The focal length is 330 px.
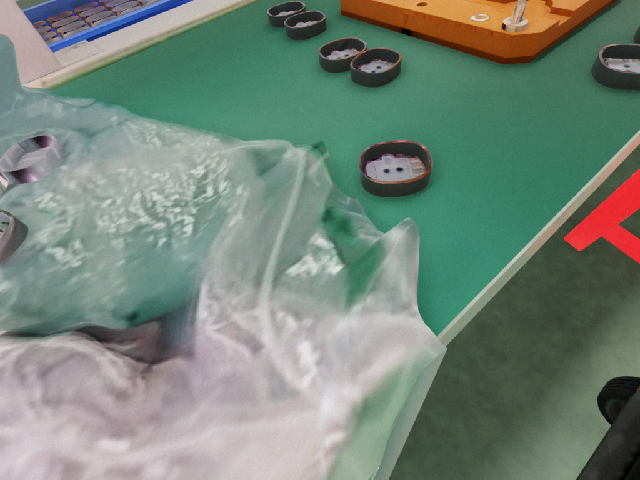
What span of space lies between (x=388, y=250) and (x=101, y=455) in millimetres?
78

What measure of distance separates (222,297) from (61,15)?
1.594ft

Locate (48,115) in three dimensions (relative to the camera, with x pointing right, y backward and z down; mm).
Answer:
(-148, -179, -68)

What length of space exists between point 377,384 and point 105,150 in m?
0.174

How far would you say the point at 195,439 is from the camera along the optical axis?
0.070m

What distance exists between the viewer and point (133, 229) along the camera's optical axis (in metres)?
0.134

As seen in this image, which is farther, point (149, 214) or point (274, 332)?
point (149, 214)

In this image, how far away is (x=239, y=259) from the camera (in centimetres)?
11.0

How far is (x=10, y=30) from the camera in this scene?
0.207 metres

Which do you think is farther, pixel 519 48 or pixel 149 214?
pixel 519 48

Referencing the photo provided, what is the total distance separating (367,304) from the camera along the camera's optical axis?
3.05 inches

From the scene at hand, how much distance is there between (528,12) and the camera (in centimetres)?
18.5

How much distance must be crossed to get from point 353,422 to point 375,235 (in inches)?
1.97

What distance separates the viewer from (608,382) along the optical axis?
0.621 metres

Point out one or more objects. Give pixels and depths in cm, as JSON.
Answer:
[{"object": "red stool", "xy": [604, 215], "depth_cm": 80.7}, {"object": "dark oval component", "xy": [405, 177], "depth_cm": 13.2}]

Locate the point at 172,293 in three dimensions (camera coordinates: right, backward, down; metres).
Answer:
(-0.049, -0.110, 0.018)

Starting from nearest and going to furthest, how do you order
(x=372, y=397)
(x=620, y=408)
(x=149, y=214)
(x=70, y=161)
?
(x=372, y=397) → (x=149, y=214) → (x=70, y=161) → (x=620, y=408)

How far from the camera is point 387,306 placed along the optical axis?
7.6cm
